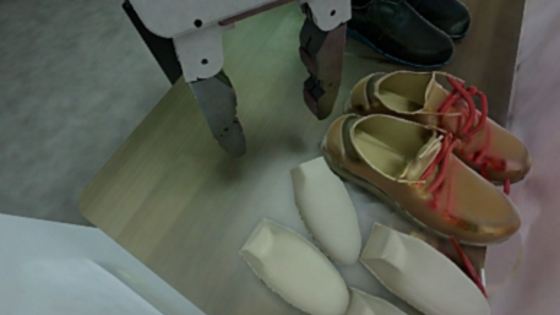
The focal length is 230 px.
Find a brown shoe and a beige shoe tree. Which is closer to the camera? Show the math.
Brown shoe: at (370, 140), depth ≈ 35.9 cm
Beige shoe tree: at (319, 218), depth ≈ 30.5 cm
Comparison: 30.5 < 35.9
Closer: beige shoe tree
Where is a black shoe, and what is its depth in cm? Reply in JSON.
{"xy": [367, 20], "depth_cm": 45.6}
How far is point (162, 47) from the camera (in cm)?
58.0
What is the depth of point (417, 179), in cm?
27.9
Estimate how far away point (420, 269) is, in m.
0.264
